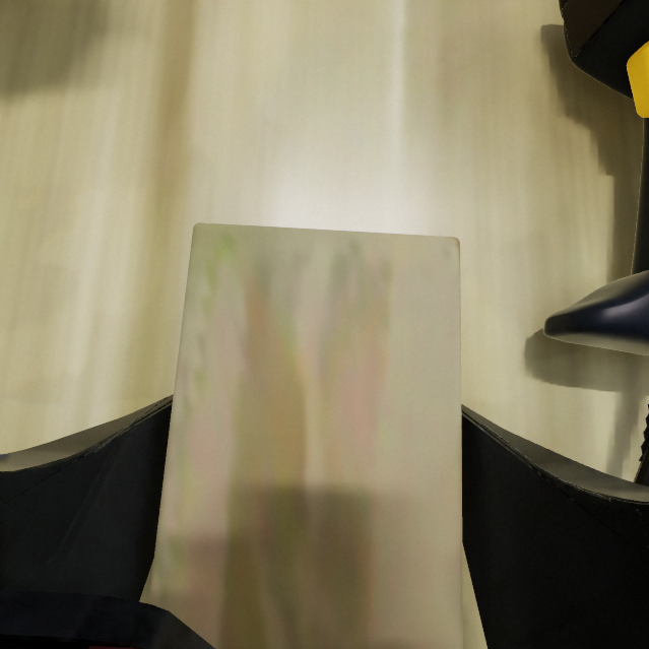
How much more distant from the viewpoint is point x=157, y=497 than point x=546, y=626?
roughly 0.041 m
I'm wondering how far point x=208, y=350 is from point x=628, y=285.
roughly 0.145 m
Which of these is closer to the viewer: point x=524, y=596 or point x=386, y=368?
point x=524, y=596
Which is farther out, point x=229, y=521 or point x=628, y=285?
point x=628, y=285
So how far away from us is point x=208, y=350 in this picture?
roughly 0.115 m
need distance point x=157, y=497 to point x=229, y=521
roughly 0.027 m
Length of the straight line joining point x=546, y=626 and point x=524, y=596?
roughly 0.008 m
